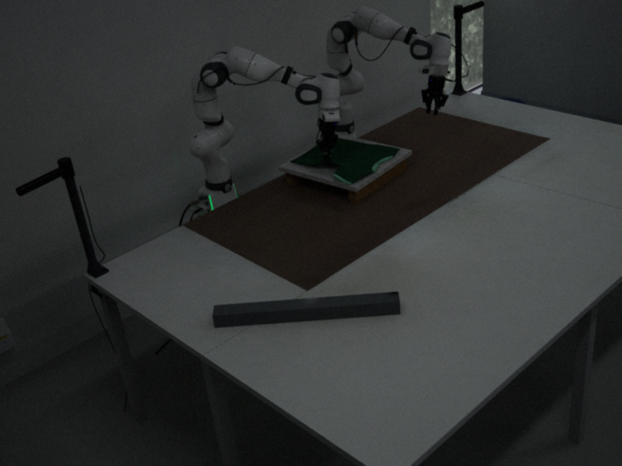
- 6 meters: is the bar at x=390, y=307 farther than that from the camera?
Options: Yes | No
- No
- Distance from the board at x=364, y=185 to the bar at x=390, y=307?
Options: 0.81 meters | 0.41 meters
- 0.81 meters
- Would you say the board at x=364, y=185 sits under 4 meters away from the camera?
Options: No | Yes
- Yes
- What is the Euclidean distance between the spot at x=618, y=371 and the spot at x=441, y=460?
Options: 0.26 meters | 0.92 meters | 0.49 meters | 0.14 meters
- 0.92 meters
